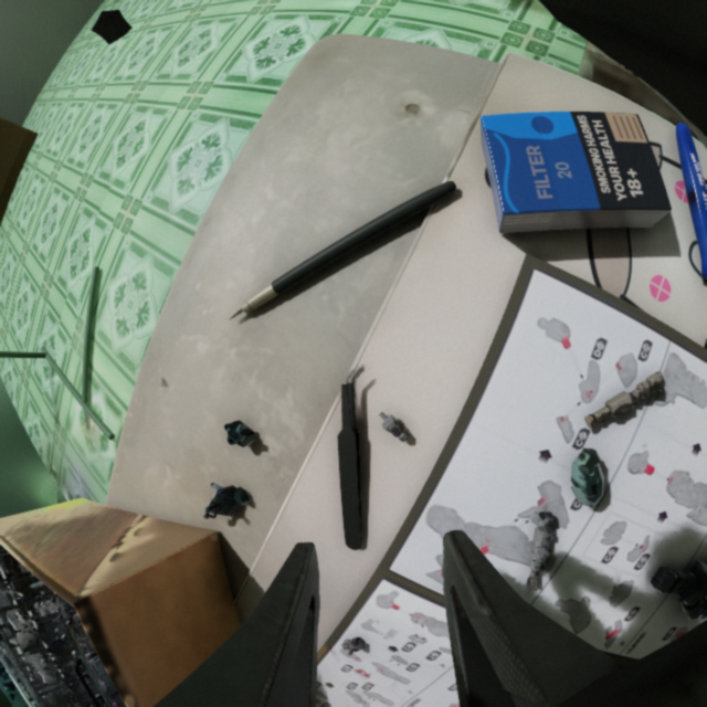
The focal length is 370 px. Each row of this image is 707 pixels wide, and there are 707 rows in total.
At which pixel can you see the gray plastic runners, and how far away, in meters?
(41, 609), 0.162 meters

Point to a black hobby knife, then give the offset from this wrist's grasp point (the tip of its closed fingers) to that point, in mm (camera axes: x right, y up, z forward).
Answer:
[347, 245], offset (-11, 111, 92)

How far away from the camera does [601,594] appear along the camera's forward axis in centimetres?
13.8

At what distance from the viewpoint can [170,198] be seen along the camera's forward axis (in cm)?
61.3

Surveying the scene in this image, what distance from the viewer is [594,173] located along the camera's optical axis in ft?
0.42

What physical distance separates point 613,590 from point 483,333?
0.540 feet

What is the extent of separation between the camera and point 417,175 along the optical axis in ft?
0.60

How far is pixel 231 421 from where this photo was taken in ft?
0.71

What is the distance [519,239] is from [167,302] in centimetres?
22.8

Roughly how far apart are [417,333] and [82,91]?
155.6 cm

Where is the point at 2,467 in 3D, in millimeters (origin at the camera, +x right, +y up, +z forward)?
(-975, -318, 653)

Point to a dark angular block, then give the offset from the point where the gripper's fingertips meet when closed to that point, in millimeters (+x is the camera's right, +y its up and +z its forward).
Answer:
(224, 507), offset (-88, -41, 114)

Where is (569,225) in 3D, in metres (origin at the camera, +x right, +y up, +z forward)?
(0.105, 0.062, 0.149)

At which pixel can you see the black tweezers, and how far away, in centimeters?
(352, 443), 17.9 centimeters

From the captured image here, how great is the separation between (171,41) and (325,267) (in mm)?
1081

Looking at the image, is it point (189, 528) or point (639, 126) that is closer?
point (639, 126)

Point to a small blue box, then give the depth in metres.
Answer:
(595, 166), 0.127 metres

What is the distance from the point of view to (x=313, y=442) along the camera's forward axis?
0.20 m

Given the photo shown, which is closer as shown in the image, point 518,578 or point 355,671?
point 518,578

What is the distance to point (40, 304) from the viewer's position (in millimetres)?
795

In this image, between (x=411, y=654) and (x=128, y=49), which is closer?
(x=411, y=654)

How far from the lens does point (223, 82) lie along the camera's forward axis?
1.940 feet
